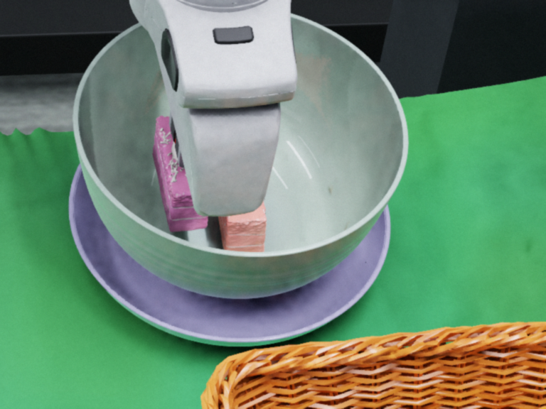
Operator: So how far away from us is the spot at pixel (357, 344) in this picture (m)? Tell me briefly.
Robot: Depth: 1.2 meters.
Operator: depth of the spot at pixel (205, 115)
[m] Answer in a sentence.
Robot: That's 1.2 meters.
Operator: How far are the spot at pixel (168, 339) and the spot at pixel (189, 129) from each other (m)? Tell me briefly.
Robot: Roughly 0.2 meters.
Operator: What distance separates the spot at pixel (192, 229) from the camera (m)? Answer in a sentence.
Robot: The spot at pixel (192, 229) sits about 1.3 meters away.
